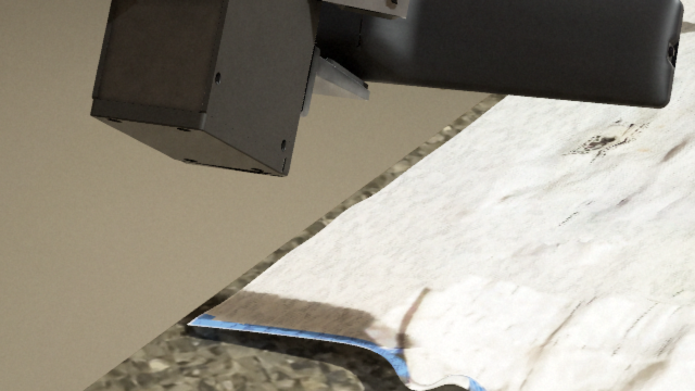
Check which of pixel x=551, y=30 and pixel x=531, y=178 is farther from the camera.
Answer: pixel x=531, y=178
Nearer to camera: pixel x=452, y=357, or pixel x=214, y=117?
Answer: pixel x=214, y=117
What's the depth to pixel x=445, y=205 in centimetres? Digits only.
Answer: 124.2
Camera distance of pixel x=344, y=323 in centimetres? Digits only.
Answer: 114.5
